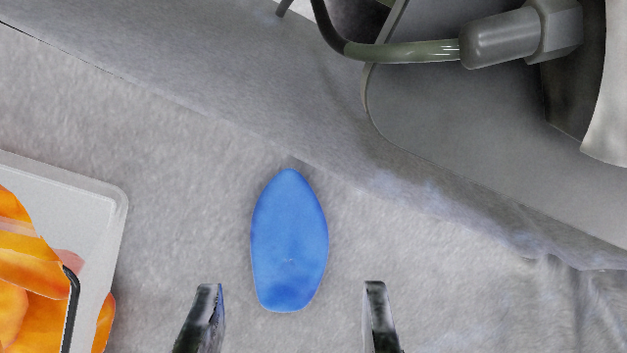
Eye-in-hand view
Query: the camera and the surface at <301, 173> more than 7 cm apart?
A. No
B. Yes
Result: B. Yes
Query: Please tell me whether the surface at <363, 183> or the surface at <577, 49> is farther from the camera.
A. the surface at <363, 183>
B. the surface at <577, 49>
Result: A. the surface at <363, 183>
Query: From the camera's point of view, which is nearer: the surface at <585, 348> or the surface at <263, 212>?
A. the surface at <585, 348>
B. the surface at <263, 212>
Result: B. the surface at <263, 212>
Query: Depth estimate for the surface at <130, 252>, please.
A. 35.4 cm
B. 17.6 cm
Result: B. 17.6 cm
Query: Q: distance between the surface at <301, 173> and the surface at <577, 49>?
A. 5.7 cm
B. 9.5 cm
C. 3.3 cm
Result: B. 9.5 cm
